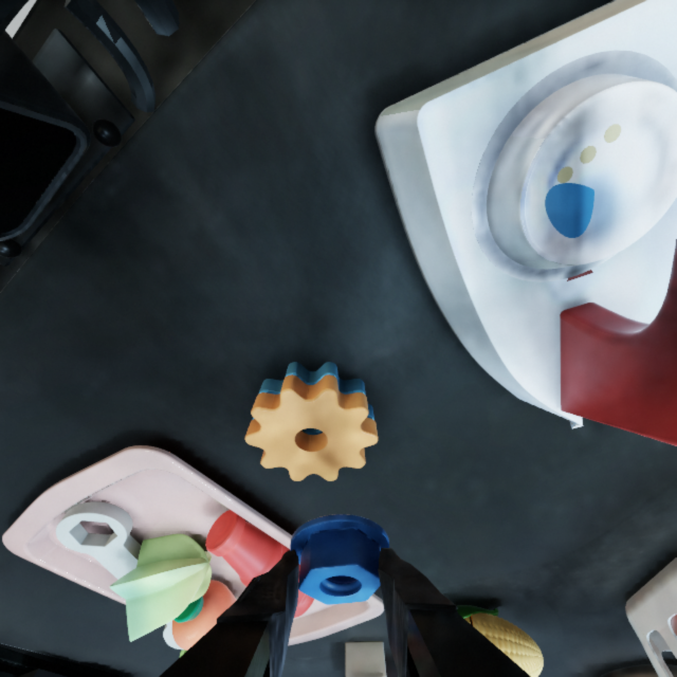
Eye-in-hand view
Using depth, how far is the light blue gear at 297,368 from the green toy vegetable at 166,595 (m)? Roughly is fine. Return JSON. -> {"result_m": 0.16}
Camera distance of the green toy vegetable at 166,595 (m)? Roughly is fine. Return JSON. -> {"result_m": 0.16}
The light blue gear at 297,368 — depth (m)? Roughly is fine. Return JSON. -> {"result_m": 0.12}
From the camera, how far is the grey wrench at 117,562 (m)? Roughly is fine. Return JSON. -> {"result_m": 0.18}
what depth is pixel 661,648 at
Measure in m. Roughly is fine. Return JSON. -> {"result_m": 0.21}
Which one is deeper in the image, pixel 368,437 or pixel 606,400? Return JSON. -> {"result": "pixel 368,437"}
